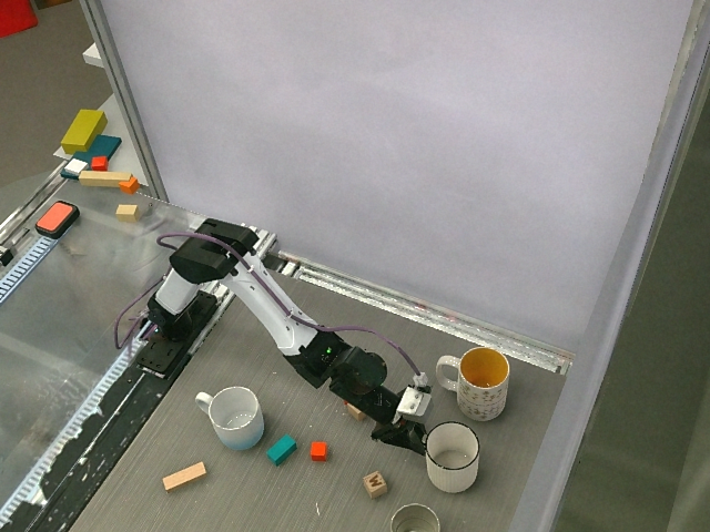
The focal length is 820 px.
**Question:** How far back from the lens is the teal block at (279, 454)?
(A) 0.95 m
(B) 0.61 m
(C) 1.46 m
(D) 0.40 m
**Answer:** (C) 1.46 m

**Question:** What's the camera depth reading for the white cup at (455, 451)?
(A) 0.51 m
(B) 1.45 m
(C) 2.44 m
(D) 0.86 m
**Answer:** (B) 1.45 m

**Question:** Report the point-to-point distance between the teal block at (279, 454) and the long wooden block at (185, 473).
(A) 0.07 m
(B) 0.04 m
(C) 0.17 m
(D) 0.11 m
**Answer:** (C) 0.17 m

